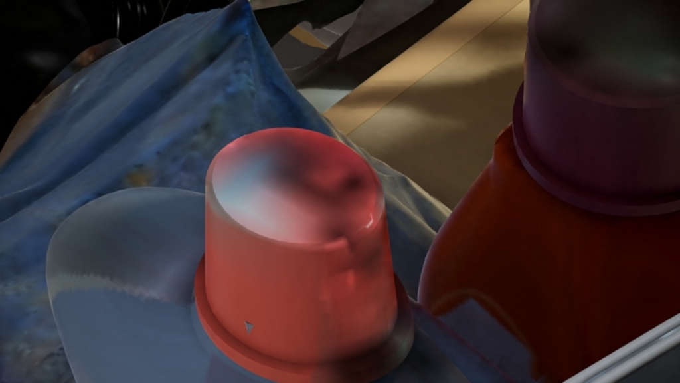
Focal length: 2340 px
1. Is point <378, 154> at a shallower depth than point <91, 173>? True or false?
False.
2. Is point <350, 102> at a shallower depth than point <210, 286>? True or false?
False.
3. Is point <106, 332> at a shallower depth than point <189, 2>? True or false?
True.
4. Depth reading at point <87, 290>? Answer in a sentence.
It's about 67.9 centimetres away.
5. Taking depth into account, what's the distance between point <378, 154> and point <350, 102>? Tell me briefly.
About 4.0 centimetres.
